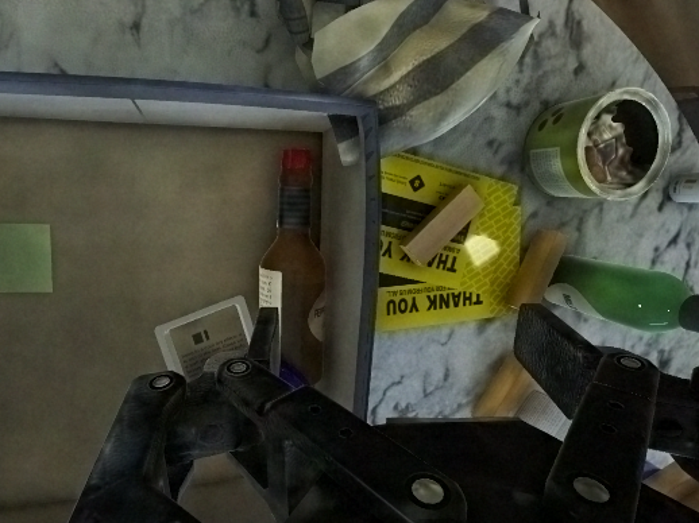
> I want to know how far the green cylindrical container at <605, 123> is from the yellow thank you mailer at <418, 297>. Roughly is fine.
20 centimeters
> how far away is the green bottle at <628, 294> from the camera in this shot
Roughly is fine.
35 centimeters
> For this image, is the wooden block at <429, 229> less than 70 centimeters away from the camera? Answer yes or no.
yes
